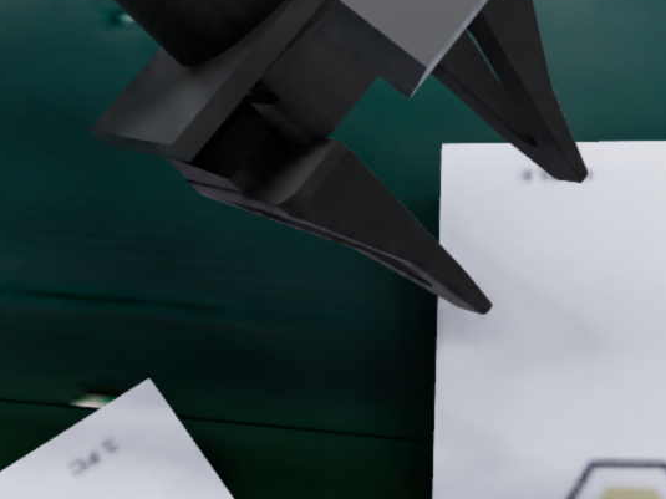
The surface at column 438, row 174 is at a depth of 22.4 in.
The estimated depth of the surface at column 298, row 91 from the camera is 15.1 in.
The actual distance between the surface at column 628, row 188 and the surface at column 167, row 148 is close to 7.6 in.
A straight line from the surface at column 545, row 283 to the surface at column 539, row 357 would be 1.0 in long.
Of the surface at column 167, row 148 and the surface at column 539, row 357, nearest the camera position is the surface at column 167, row 148.
